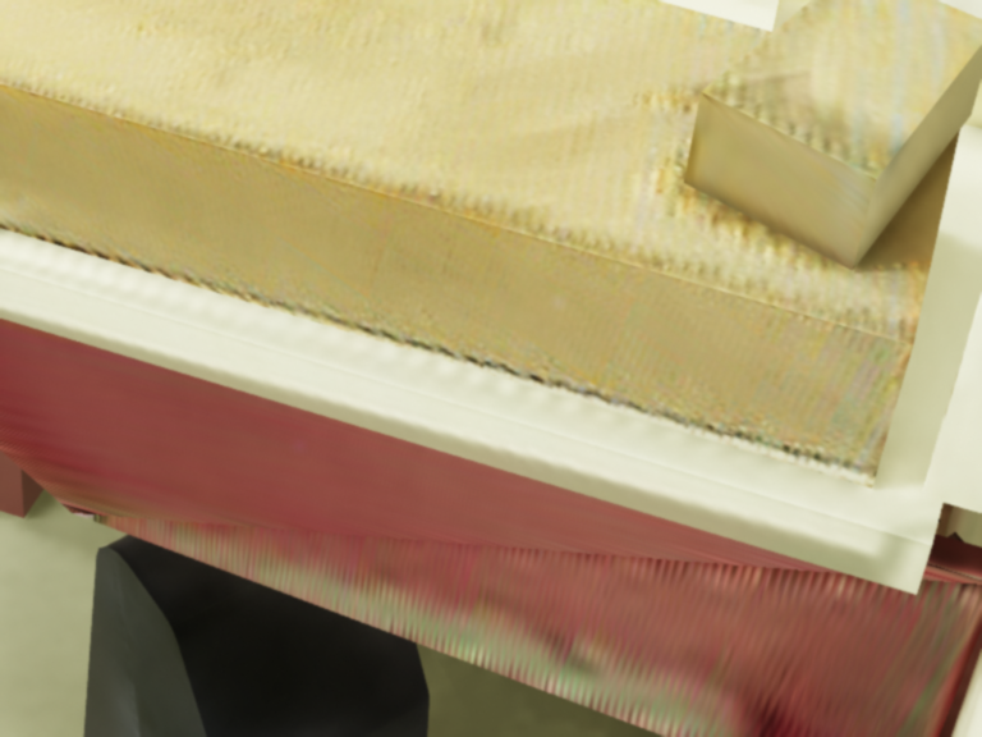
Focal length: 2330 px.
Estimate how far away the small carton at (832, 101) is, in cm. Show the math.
Actual span ~ 9.6 cm
Opposite edges: (744, 55), (938, 156)
Apparent span = sqrt((938 - 744)**2 + (156 - 55)**2) = 219 px
Distance = focal length * actual span / apparent span = 2330 * 9.6 / 219 = 102.1 cm
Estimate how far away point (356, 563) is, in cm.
111.1
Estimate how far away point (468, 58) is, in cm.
101.8
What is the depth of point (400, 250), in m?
0.957
